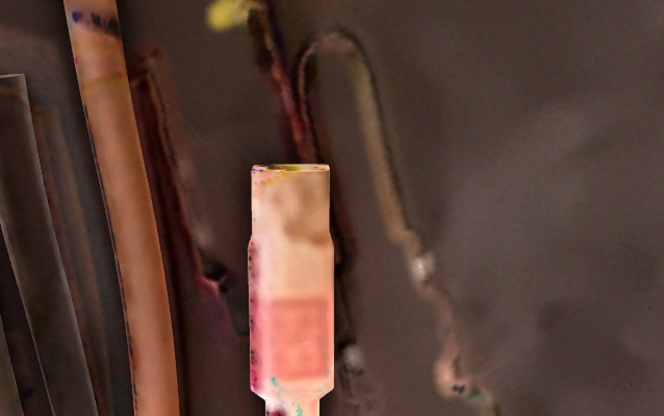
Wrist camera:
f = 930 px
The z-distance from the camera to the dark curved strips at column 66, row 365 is 185 millimeters.
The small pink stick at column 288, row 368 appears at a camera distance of 187 millimeters.
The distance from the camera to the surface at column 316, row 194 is 180 millimeters.
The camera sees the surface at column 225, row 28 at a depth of 183 millimeters.
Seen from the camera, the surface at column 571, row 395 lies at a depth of 201 millimeters.
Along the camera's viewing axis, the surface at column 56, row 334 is 183 millimeters out.
